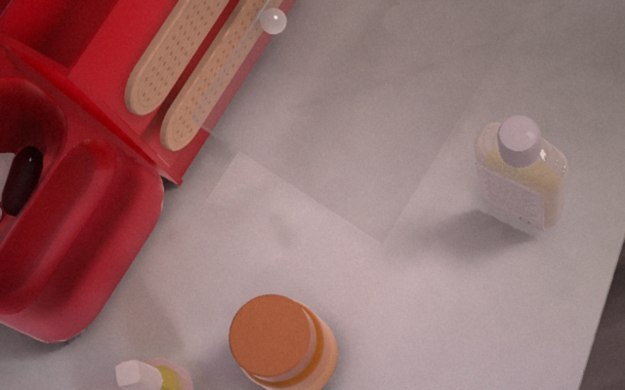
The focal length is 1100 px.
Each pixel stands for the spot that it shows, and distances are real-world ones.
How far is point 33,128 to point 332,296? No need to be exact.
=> about 23 centimetres
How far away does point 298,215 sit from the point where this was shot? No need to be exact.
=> about 68 centimetres
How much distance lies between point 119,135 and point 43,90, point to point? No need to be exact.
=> about 6 centimetres
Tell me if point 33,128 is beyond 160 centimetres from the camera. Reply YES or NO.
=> NO
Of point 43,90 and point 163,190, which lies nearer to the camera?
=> point 43,90
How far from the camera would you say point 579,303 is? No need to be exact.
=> about 63 centimetres
